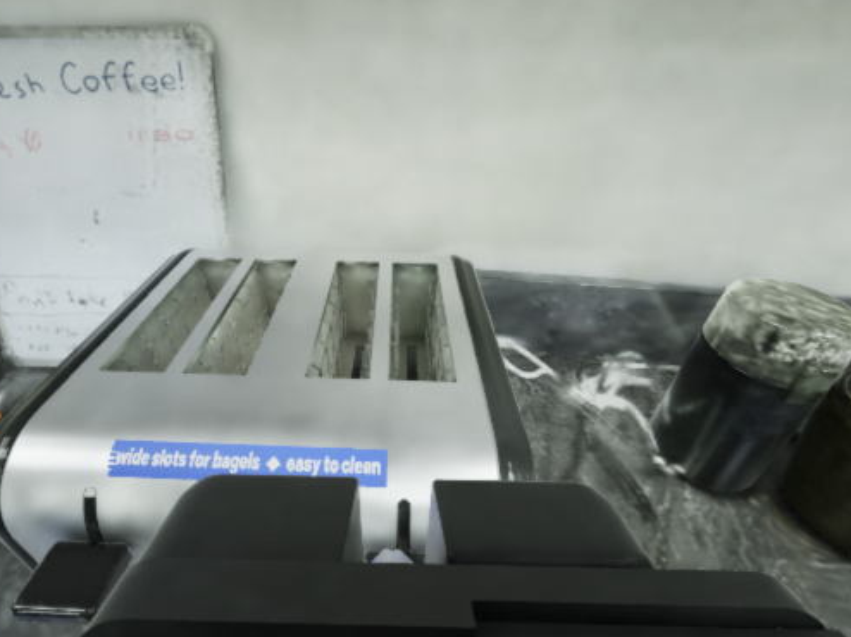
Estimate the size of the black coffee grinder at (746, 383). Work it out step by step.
True size ≈ 18.7 cm
Edges: (682, 473), (814, 289)
Size in the image = sqrt((814 - 682)^2 + (473 - 289)^2) = 226 px
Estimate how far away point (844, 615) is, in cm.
27.9
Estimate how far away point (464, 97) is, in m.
0.38
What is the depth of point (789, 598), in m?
0.03
